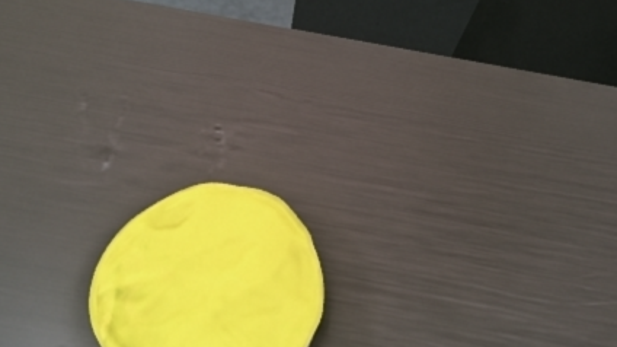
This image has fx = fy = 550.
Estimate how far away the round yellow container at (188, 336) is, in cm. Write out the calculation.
Actual size ≈ 9.0 cm
Opposite edges: (90, 295), (322, 295)
Size in pixels = 322 − 90 = 232 px
Depth = focal length × actual size / size in pixels = 550 × 9.0 / 232 = 21.3 cm
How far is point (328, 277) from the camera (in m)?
0.242
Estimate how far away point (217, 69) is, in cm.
30.7
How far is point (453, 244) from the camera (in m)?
0.257
